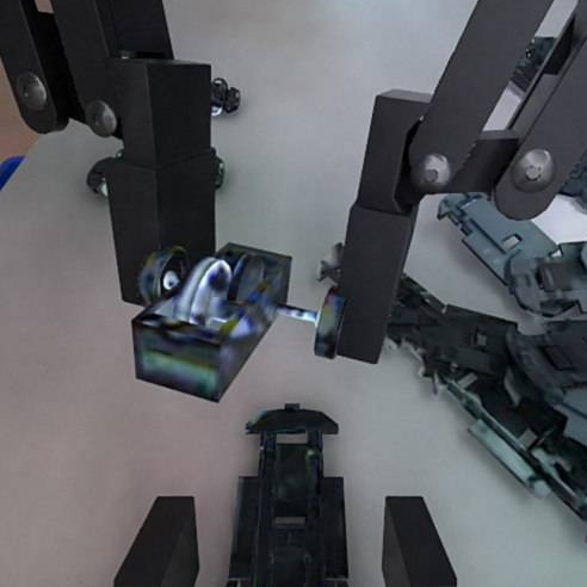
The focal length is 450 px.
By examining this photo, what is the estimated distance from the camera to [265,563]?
11.1cm

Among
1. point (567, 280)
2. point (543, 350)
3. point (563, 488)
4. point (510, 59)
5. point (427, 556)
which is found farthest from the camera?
point (567, 280)

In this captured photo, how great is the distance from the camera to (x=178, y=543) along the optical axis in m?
0.078

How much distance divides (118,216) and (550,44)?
34.1 centimetres

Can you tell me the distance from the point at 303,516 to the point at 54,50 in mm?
115

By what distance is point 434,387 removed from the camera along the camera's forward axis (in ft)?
0.454

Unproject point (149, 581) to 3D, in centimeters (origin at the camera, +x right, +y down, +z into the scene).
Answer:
(-2.2, 4.5, 6.9)

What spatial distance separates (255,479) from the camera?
4.96 inches

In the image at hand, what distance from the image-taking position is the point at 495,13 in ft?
0.138

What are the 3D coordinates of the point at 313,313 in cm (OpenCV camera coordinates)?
(0.3, 0.3, 6.2)

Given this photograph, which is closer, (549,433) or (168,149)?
(168,149)

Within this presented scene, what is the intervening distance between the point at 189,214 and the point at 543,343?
120 mm

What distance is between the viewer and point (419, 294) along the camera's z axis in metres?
0.164

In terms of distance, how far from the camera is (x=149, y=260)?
0.206 ft

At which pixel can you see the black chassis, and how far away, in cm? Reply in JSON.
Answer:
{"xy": [259, 499], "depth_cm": 11.9}

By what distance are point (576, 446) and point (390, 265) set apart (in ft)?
0.374

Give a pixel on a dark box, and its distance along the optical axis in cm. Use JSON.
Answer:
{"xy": [230, 325], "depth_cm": 4.7}

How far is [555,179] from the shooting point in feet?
0.152

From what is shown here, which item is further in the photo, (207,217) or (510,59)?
(207,217)
